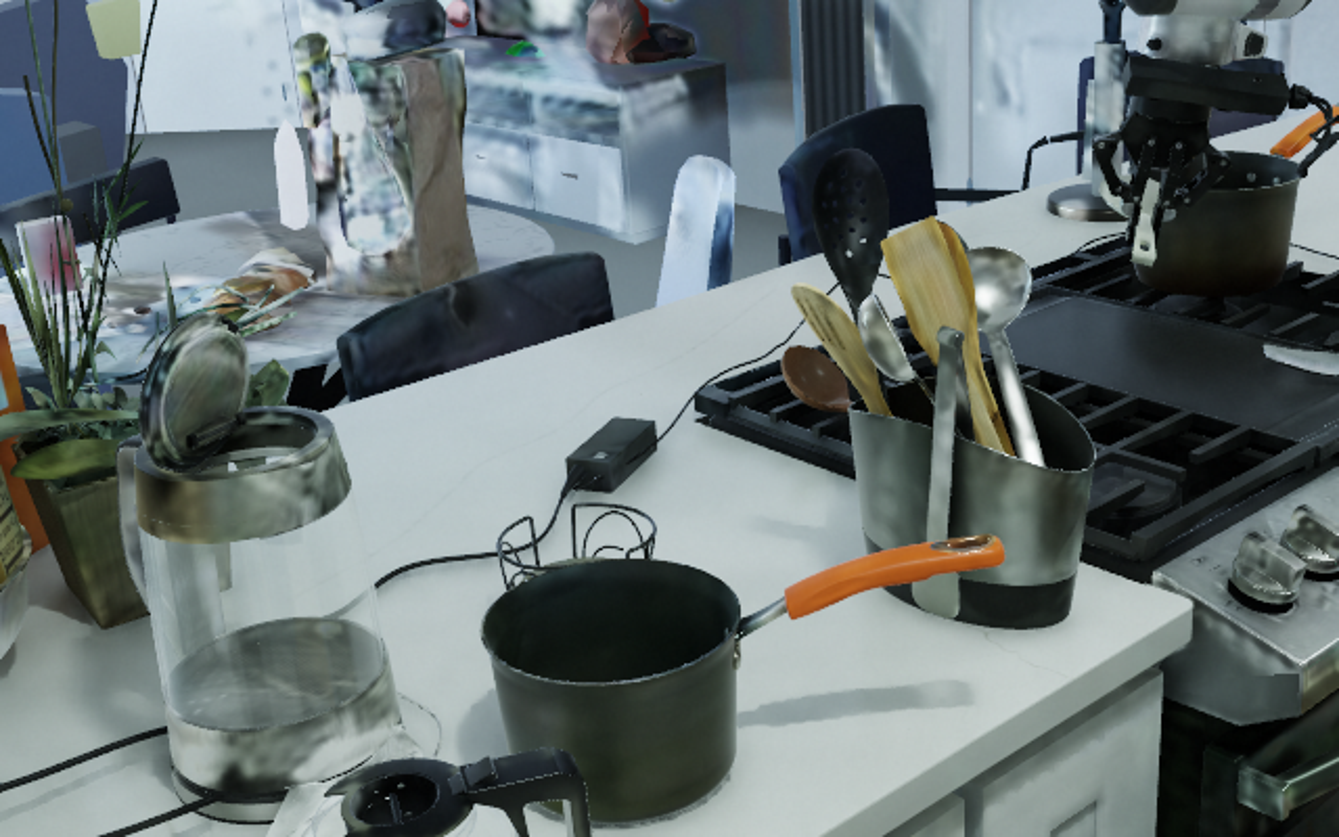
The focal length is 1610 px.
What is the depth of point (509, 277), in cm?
211.6
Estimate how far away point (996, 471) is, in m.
1.155
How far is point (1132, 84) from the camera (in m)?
1.440
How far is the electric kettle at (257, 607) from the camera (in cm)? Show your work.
Actual size ~ 30.8 cm
Edge pixels: (191, 316), (298, 784)
Size in the image = sqrt((298 - 191)**2 + (784 - 316)**2) = 480 px
Distance from the camera = focal length * actual size / size in the image = 1610 * 30.8 / 480 = 103.3 cm
